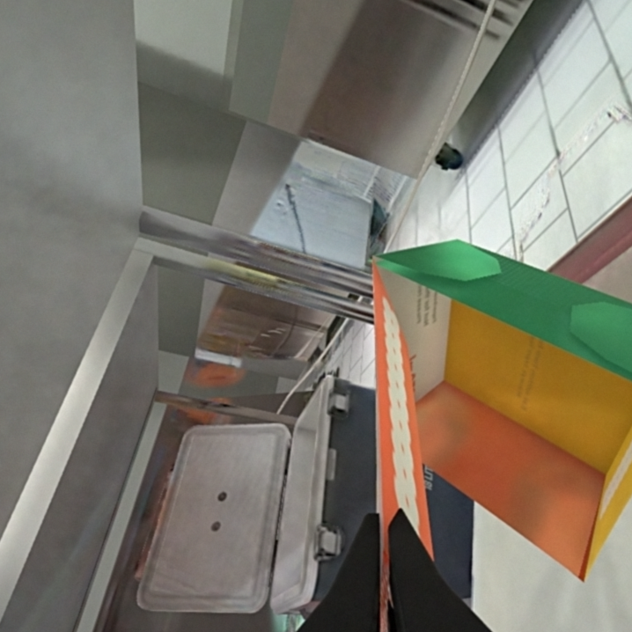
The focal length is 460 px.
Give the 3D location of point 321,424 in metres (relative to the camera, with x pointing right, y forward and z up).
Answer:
(0.014, 0.776, -0.185)

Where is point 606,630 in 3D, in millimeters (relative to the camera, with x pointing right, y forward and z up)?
(169, 245, -184)

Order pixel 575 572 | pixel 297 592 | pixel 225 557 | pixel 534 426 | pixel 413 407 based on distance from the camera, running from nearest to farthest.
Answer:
pixel 413 407 → pixel 575 572 → pixel 534 426 → pixel 297 592 → pixel 225 557

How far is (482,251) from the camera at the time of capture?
0.176m

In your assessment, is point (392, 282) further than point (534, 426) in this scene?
No

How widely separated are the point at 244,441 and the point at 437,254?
920mm

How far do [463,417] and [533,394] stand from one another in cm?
3.8

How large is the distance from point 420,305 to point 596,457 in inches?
3.94

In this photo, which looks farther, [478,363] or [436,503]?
[436,503]

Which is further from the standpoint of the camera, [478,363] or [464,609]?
[478,363]

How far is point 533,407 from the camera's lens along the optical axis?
0.651 feet

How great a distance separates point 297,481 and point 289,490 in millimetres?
23

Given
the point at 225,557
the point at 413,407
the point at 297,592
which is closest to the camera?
the point at 413,407

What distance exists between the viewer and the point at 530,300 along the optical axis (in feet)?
0.471

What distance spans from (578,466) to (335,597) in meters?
0.166

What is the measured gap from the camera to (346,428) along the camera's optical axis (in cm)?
77.8

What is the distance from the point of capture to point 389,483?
0.322 ft

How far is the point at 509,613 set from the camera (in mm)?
325

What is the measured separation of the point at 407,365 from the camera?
0.155m

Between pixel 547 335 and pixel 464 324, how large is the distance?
8.1 cm

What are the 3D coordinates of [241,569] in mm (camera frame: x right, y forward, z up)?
(-131, 850, -466)

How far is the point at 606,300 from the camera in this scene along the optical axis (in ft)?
0.473

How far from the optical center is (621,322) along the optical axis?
0.131 m
